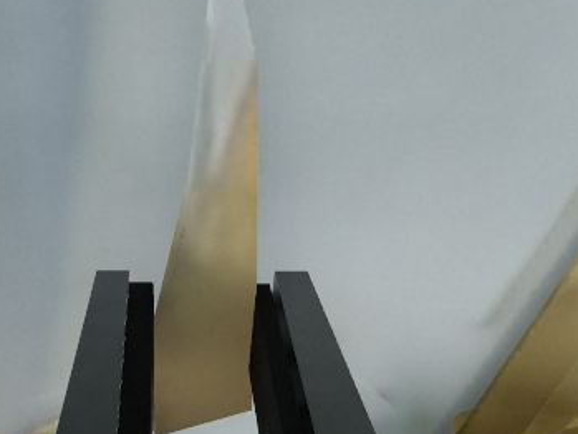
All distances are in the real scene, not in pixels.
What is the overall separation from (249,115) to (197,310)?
0.084ft

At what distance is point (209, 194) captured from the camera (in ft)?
0.226

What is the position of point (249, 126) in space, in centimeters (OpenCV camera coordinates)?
(-0.4, -0.9, 6.6)

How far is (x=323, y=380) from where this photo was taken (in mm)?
65

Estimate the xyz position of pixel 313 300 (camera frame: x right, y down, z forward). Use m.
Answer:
(0.002, 0.010, 0.076)

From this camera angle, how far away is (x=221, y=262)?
74mm

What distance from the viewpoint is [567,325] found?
13.0 cm

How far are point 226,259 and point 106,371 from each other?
0.019 metres

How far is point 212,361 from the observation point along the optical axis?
81 mm

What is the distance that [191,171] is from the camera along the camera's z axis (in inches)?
2.69

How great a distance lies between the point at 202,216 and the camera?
0.230 feet

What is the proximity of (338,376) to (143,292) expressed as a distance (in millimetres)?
24

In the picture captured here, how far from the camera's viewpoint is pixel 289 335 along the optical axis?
7.1 cm

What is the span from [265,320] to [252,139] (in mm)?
21

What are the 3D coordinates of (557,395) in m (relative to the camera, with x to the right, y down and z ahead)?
(0.051, 0.036, 0.140)

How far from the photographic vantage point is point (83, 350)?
0.211ft

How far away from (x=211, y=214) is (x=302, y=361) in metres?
0.018
